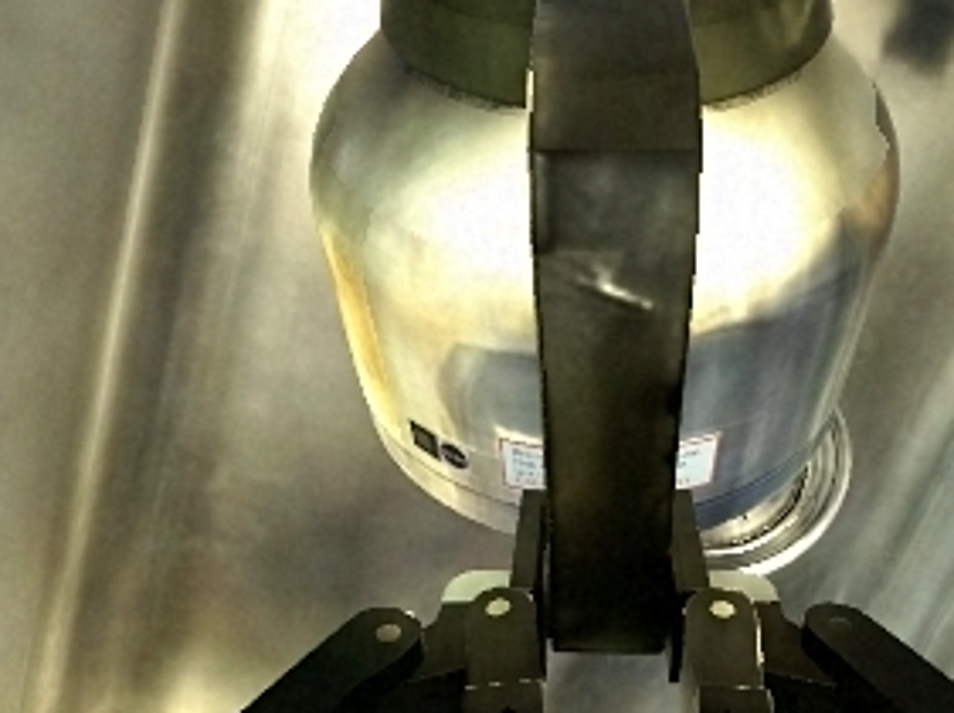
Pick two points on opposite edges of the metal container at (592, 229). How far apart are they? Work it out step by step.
Physical span ≈ 13.7 cm
Edge pixels: (323, 249), (886, 249)
Apparent span = 886 - 323 = 563 px
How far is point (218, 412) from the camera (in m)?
0.389
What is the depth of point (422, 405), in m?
0.223
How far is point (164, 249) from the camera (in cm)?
35.3
